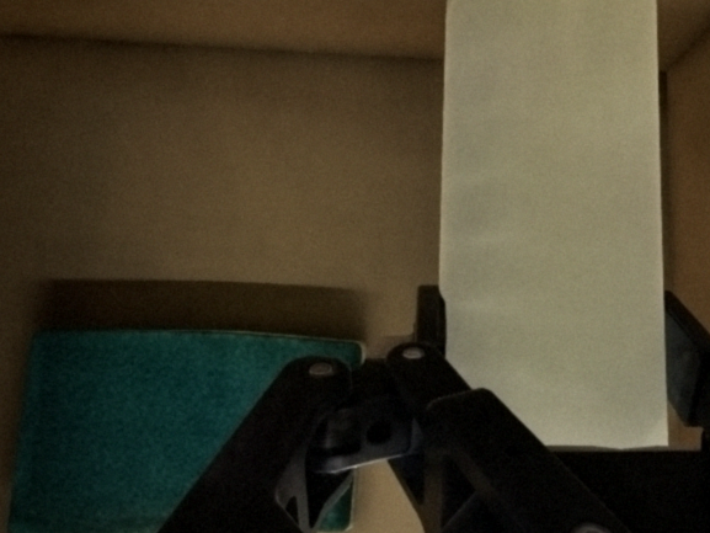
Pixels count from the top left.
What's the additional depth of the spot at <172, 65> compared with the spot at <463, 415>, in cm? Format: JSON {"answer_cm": 16.8}
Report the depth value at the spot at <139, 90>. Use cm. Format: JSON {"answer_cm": 25.9}
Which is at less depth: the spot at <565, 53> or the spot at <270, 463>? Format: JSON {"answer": "spot at <270, 463>"}
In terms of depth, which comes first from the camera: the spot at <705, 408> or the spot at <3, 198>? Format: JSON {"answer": "spot at <705, 408>"}
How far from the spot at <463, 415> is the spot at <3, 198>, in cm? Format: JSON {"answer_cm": 23.7}
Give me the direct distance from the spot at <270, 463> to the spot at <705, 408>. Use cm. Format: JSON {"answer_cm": 9.7}
